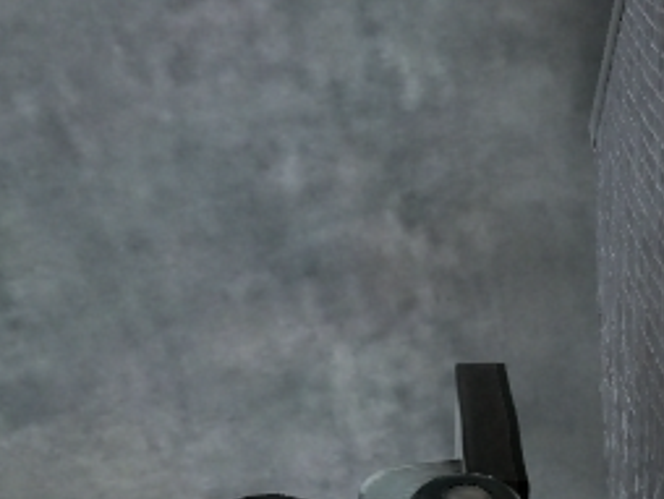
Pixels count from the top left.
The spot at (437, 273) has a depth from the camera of 255 mm.
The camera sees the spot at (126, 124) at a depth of 220 mm.
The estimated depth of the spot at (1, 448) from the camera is 256 mm.
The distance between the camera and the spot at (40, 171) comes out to 223 mm.
